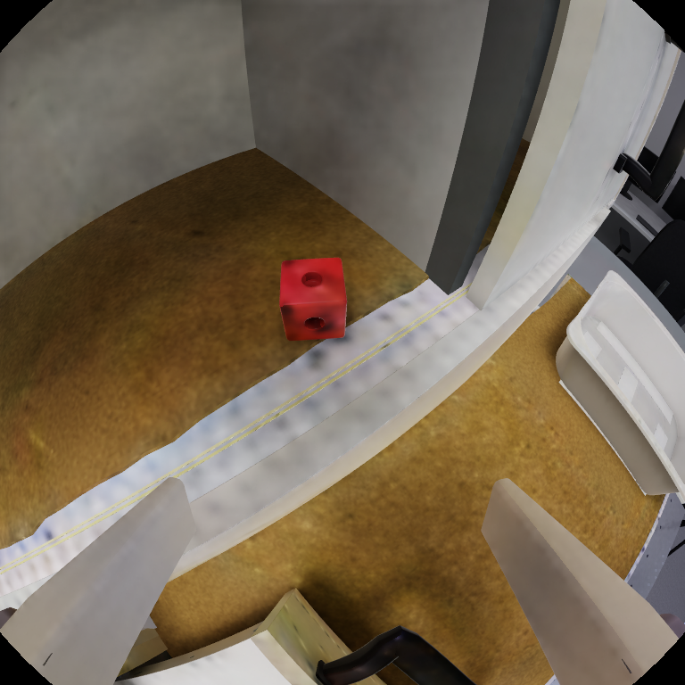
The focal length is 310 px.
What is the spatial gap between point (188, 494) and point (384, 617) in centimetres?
31.1

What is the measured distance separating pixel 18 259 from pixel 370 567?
561 mm

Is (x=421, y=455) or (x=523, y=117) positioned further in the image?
(x=421, y=455)

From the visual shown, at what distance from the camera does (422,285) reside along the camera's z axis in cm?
21.0

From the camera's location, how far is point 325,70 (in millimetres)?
167

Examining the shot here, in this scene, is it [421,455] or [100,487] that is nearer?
[100,487]

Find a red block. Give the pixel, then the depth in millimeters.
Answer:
(316, 300), 152 millimeters

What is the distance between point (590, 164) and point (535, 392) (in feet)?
1.219

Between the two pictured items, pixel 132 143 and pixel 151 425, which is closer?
pixel 151 425

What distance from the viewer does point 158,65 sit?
183 mm

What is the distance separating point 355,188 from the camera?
22.7 centimetres

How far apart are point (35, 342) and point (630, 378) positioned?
87.8 cm

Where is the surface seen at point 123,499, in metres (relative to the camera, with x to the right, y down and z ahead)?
(-0.120, 0.085, 0.124)

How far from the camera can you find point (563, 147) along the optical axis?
96 mm

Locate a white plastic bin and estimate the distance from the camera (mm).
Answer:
(613, 356), 452 mm

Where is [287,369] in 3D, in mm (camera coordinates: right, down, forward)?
(-31, 15, 172)

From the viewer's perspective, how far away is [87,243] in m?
0.237

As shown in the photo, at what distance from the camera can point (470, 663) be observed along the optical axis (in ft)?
0.707

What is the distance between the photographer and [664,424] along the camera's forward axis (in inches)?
14.53
